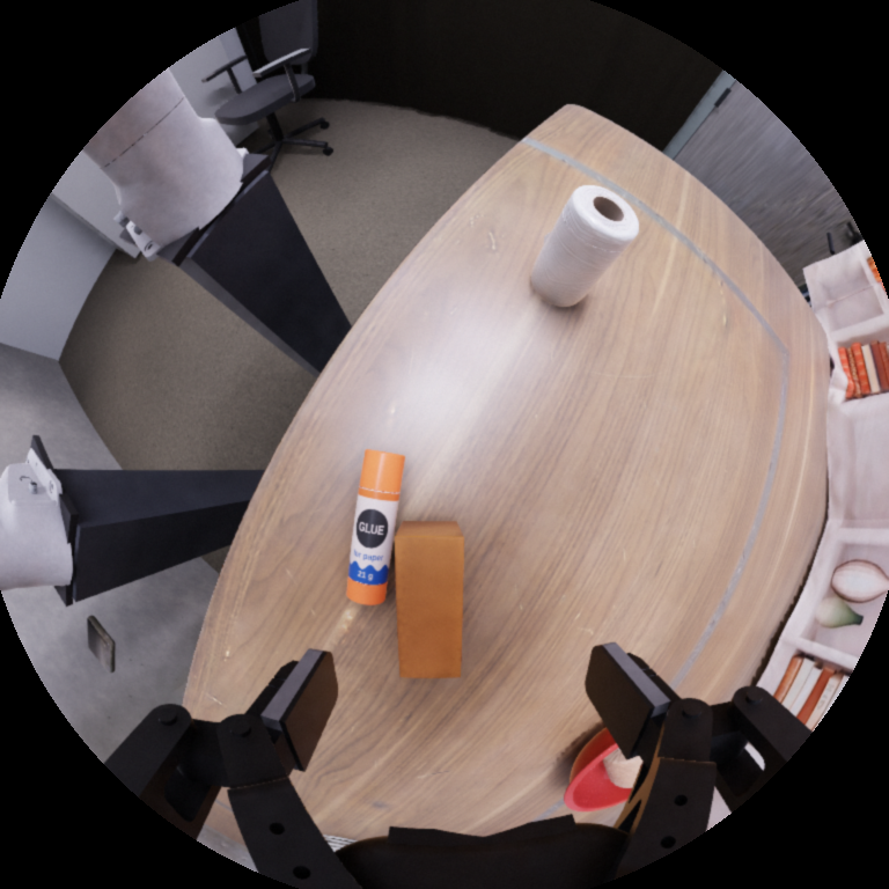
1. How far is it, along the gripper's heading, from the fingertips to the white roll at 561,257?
That'd be 0.086 m.
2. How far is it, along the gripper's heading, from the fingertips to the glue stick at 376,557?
That'd be 0.107 m.
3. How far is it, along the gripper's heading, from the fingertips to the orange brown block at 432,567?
That'd be 0.083 m.
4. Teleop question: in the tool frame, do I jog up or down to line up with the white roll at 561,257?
Go up.
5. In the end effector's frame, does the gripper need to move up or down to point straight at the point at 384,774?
Go down.
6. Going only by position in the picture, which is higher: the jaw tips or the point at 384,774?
In the picture, the jaw tips appear higher than the point at 384,774.
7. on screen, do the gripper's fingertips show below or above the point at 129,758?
In the picture, the gripper's fingertips are above the point at 129,758.
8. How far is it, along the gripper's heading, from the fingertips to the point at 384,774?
That'd be 0.124 m.
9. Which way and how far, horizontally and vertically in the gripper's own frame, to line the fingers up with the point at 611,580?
Move 0.134 m to the right and 0.034 m down.
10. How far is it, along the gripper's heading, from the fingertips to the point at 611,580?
That'd be 0.140 m.
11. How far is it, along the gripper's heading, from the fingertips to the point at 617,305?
That'd be 0.148 m.
